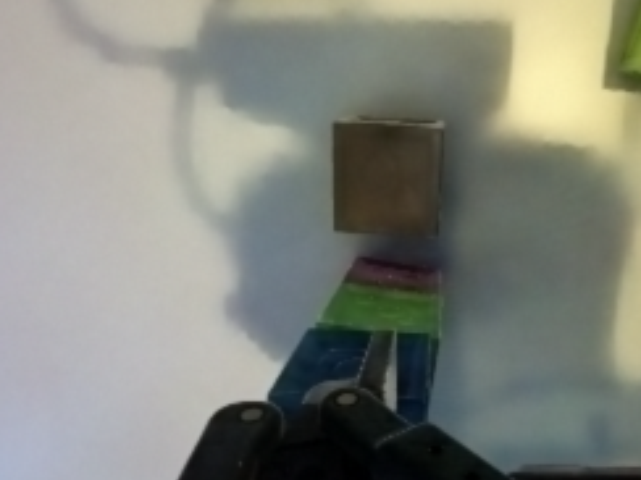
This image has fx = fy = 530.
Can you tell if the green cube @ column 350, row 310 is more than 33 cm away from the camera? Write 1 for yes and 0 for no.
0
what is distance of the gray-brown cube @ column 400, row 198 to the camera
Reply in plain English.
It's 26.5 cm away.
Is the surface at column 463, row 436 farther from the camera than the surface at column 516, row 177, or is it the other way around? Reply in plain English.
the surface at column 463, row 436
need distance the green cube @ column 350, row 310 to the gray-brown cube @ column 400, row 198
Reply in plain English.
6.2 cm
